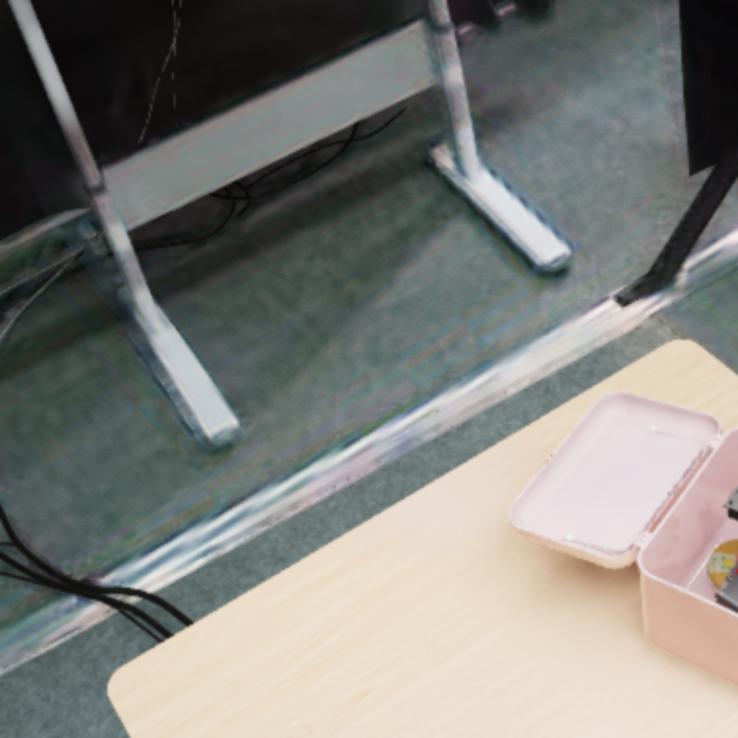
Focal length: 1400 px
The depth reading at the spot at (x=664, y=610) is 1.34m.
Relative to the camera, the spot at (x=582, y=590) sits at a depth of 1.47m.
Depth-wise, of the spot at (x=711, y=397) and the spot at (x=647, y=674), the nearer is the spot at (x=647, y=674).
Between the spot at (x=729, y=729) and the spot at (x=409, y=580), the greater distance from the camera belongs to the spot at (x=409, y=580).
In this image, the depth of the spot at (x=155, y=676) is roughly 1.50m.
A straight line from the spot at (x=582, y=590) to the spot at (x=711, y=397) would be 0.31m long.
